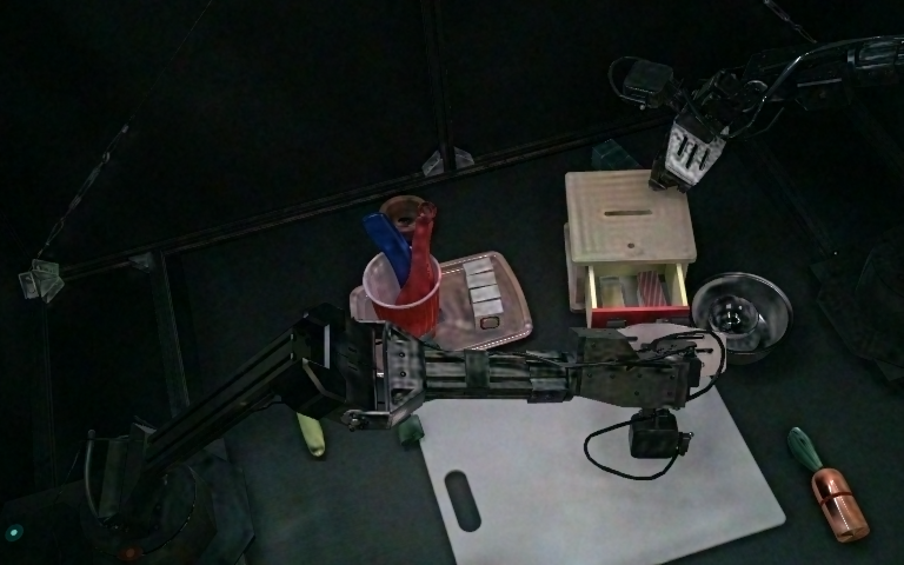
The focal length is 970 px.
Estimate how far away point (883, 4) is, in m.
1.32
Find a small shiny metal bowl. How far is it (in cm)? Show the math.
Pixel: (743, 318)
Edges: (708, 317), (759, 317)
Span in the image = 759 − 708 = 51 px
True span ≈ 6.1 cm
Depth = focal length × true span / span in the image = 970 × 6.1 / 51 = 116.0 cm
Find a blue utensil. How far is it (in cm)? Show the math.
Pixel: (399, 253)
Edges: (372, 213), (409, 275)
Span in the image = √((409 − 372)² + (275 − 213)²) = 72 px
True span ≈ 9.2 cm
Depth = focal length × true span / span in the image = 970 × 9.2 / 72 = 123.9 cm
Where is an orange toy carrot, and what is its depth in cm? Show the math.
Pixel: (839, 517)
Edges: (799, 428), (856, 539)
Span in the image = √((856 − 799)² + (539 − 428)²) = 125 px
True span ≈ 13.2 cm
Depth = focal length × true span / span in the image = 970 × 13.2 / 125 = 102.4 cm
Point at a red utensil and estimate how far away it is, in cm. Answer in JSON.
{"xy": [416, 291], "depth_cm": 119.3}
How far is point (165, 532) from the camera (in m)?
1.00
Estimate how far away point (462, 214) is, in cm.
137.8
